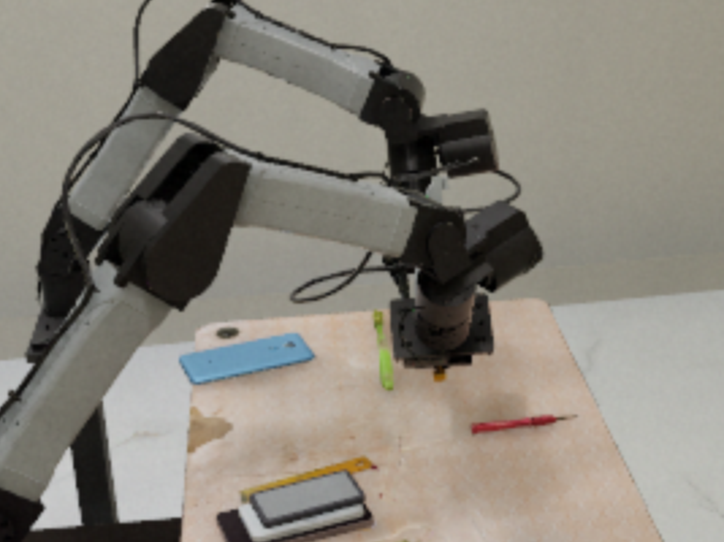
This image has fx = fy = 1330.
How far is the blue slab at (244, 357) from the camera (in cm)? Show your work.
Actual size ≈ 15.0 cm
Edges: (185, 370), (308, 345)
Size in pixels = sqrt((308 - 185)^2 + (370 - 345)^2) = 126 px
Depth = focal length * actual size / size in pixels = 1330 * 15.0 / 126 = 158.3 cm
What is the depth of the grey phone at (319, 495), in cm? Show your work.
Actual size ≈ 10.6 cm
Edges: (255, 511), (360, 485)
Size in pixels = sqrt((360 - 255)^2 + (511 - 485)^2) = 108 px
Depth = focal length * actual size / size in pixels = 1330 * 10.6 / 108 = 130.5 cm
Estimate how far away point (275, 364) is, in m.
1.578
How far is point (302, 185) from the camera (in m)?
1.120
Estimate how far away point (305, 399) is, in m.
1.515
